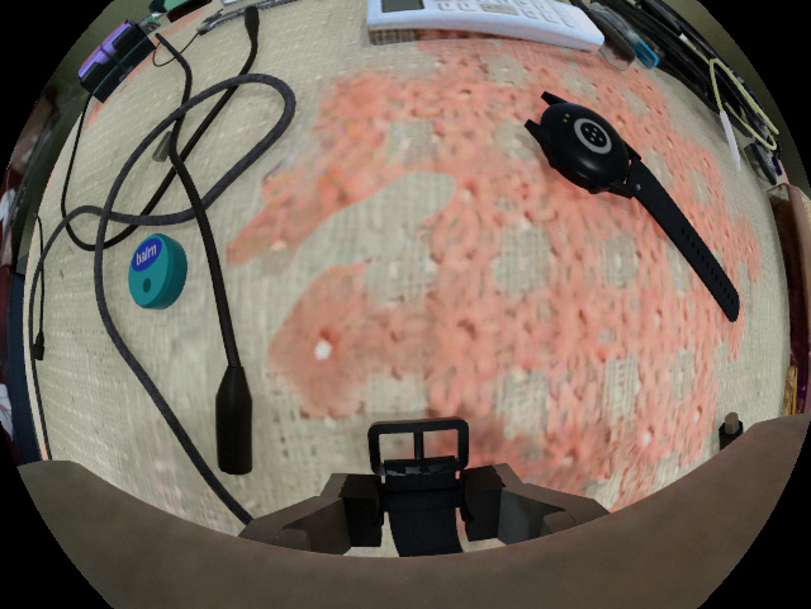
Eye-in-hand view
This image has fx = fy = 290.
How far is it from the fingertips to the steel spanner? Reply in plain English.

It measures 298 millimetres.

Please report the left/right offset of the long grey braided cable at (181, 433) from the gripper. Reply in plain English.

Best guess: 97 millimetres to the left.

Find the gripper-frame vertical offset from the pointing axis to the long grey braided cable at (181, 433). Reply in plain English.

6 millimetres up relative to the gripper axis.

